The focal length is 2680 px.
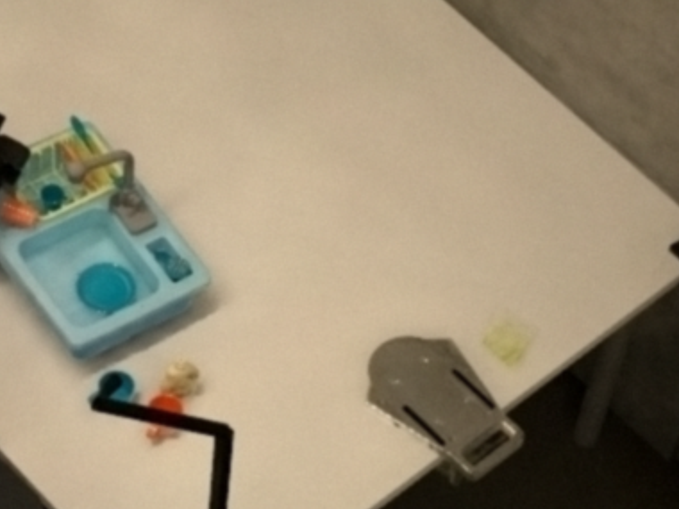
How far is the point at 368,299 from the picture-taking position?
4.455m

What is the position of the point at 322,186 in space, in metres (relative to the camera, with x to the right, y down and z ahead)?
(-0.029, -0.116, 4.587)

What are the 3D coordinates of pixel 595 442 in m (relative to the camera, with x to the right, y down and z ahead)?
(0.489, 0.358, 5.103)

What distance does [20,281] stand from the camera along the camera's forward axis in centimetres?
430.7

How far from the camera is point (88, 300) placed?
4348 mm

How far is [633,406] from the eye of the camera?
5096 mm

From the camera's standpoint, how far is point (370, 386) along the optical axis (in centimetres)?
432.5

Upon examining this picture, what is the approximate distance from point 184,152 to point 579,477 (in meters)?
1.043

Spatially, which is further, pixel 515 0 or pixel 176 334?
pixel 515 0

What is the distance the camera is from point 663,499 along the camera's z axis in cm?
505.2

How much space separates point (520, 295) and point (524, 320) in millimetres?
51

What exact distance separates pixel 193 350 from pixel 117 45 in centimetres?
66.3

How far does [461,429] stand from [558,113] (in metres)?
0.716

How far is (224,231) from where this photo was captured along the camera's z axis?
4.511 metres

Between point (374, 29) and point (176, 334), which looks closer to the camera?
point (176, 334)

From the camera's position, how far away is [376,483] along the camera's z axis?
13.921ft
